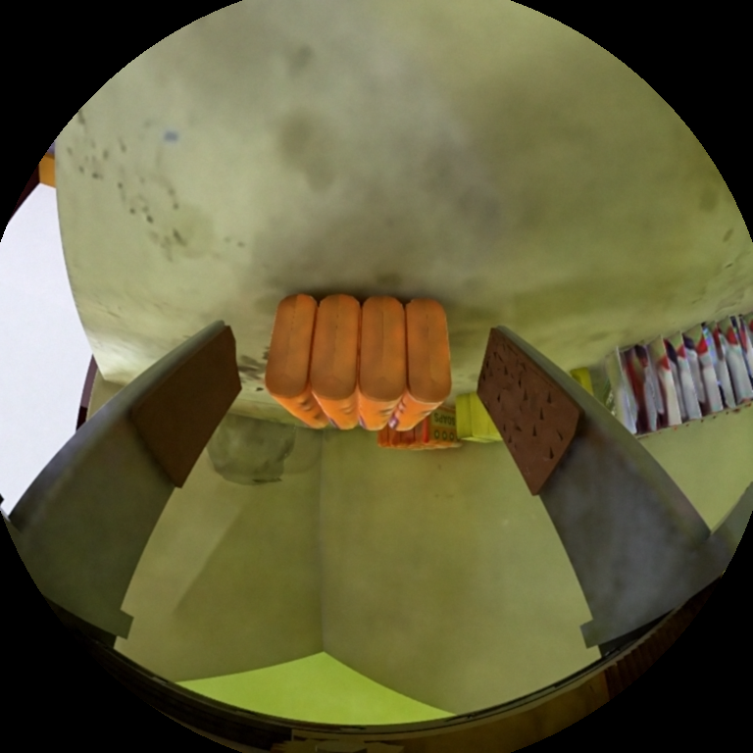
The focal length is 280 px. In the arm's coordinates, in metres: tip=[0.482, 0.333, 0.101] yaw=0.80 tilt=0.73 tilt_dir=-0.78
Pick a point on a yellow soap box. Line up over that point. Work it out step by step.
Yellow soap box: pixel (468, 433)
Spot straight below the gripper: (361, 289)
Gap right in the image ≈ 0.086 m
Gap up in the image ≈ -0.130 m
Image right, in the arm's axes = (cos(yaw), sin(yaw)) = (cos(0.80), sin(0.80)) = (0.697, 0.717)
Image up, in the arm's axes = (-sin(yaw), cos(yaw)) = (-0.717, 0.697)
Move = gap right × image right + gap up × image up = 0.086 × (0.697, 0.717) + (-0.130) × (-0.717, 0.697) = (0.153, -0.029) m
Goal = tip + move = (0.482, 0.333) + (0.153, -0.029) = (0.635, 0.304) m
Distance to move = √(0.153² + (-0.029)²) = 0.156 m
Lined up before moving (within 0.02 m)? 0.156 ≥ 0.02, so no
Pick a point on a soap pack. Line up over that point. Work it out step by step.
Soap pack: pixel (685, 342)
Spot straight below the gripper: (361, 289)
Gap right in the image ≈ 0.201 m
Gap up in the image ≈ 0.010 m, after correcting for the viewing angle (in raw pixels, the point is below the landing spot)
Image right, in the arm's axes = (cos(yaw), sin(yaw)) = (cos(0.80), sin(0.80)) = (0.697, 0.717)
Image up, in the arm's axes = (-sin(yaw), cos(yaw)) = (-0.717, 0.697)
Move = gap right × image right + gap up × image up = 0.201 × (0.697, 0.717) + 0.010 × (-0.717, 0.697) = (0.133, 0.151) m
Goal = tip + move = (0.482, 0.333) + (0.133, 0.151) = (0.615, 0.484) m
Distance to move = √(0.133² + 0.151²) = 0.201 m
Lined up before moving (within 0.02 m)? 0.201 ≥ 0.02, so no
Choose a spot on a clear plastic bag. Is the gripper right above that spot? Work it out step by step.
Clear plastic bag: pixel (237, 439)
Spot straight below the gripper: (361, 289)
Gap right in the image ≈ -0.158 m
Gap up in the image ≈ -0.247 m
Image right, in the arm's axes = (cos(yaw), sin(yaw)) = (cos(0.80), sin(0.80)) = (0.697, 0.717)
Image up, in the arm's axes = (-sin(yaw), cos(yaw)) = (-0.717, 0.697)
Move = gap right × image right + gap up × image up = -0.158 × (0.697, 0.717) + (-0.247) × (-0.717, 0.697) = (0.067, -0.285) m
Goal = tip + move = (0.482, 0.333) + (0.067, -0.285) = (0.549, 0.048) m
Distance to move = √(0.067² + (-0.285)²) = 0.293 m
Lined up (within 0.02 m)? 0.293 ≥ 0.02, so no
